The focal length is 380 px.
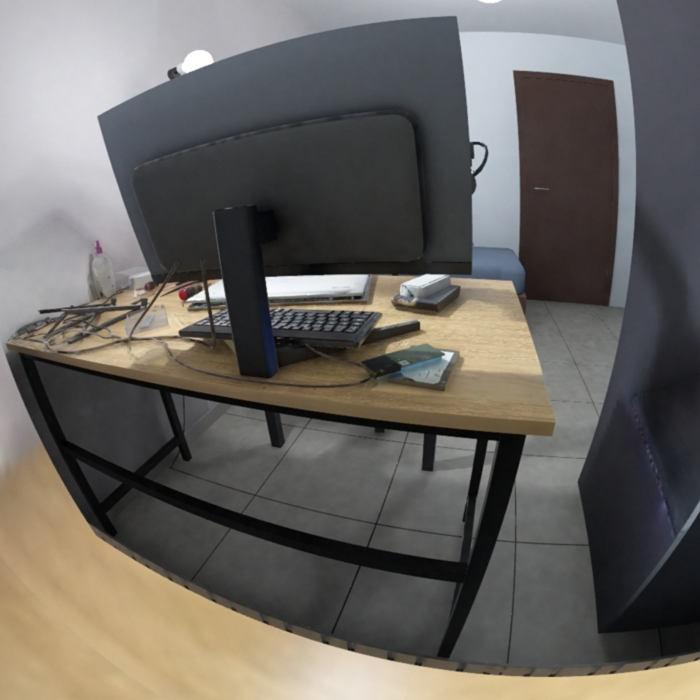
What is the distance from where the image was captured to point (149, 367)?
1.725ft

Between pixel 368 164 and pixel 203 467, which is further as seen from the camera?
pixel 203 467

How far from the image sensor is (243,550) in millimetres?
1029

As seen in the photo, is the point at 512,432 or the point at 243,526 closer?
the point at 512,432

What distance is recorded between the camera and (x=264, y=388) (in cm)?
45.0

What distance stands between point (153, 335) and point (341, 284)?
402mm

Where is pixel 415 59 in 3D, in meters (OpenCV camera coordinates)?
(0.074, -0.315, 0.321)

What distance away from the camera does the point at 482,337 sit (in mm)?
552

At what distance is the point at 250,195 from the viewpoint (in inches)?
17.50

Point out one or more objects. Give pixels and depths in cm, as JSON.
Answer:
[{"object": "black laptop stand", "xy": [99, 310], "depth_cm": 71.2}, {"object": "electronic component", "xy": [380, 365], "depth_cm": 44.8}, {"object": "black keyboard", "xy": [292, 331], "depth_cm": 52.8}, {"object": "laptop hard disk", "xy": [432, 371], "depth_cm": 44.7}, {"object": "dark grey flat box", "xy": [433, 304], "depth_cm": 64.6}, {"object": "black monitor", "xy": [338, 154], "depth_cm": 38.8}]

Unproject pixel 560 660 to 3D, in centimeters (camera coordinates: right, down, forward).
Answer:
(52.2, 76.1, 59.9)

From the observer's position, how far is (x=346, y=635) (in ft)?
2.51

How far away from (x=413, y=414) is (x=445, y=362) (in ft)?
0.35

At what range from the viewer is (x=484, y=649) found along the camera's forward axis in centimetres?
68.2

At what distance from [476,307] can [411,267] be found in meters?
0.25

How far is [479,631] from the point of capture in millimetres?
734

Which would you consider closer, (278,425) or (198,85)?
(198,85)

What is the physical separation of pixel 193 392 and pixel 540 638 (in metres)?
0.99
